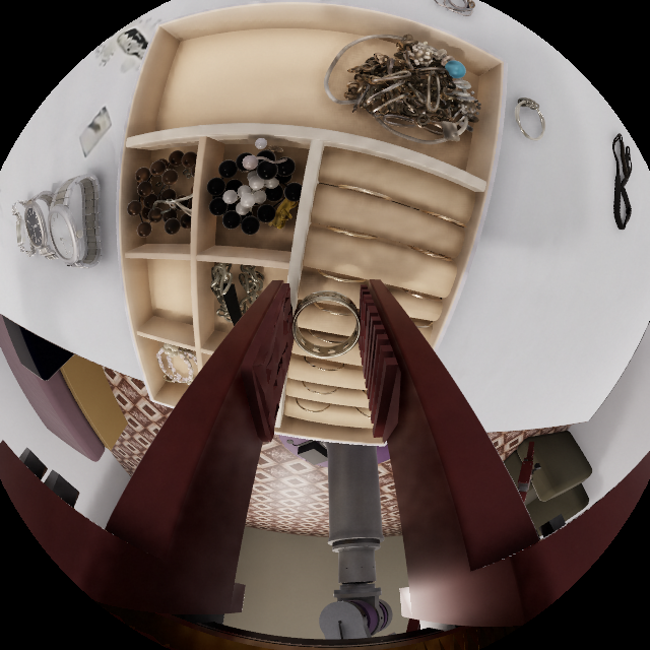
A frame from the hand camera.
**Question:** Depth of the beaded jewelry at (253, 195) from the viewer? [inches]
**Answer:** ~3.1 in

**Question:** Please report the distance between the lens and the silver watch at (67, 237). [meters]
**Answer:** ~0.074 m

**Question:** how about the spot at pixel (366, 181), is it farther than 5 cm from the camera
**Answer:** yes

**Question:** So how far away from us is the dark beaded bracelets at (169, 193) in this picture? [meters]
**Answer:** ~0.083 m

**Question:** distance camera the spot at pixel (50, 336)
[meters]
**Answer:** ~0.140 m

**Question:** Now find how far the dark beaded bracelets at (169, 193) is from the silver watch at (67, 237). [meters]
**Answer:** ~0.069 m

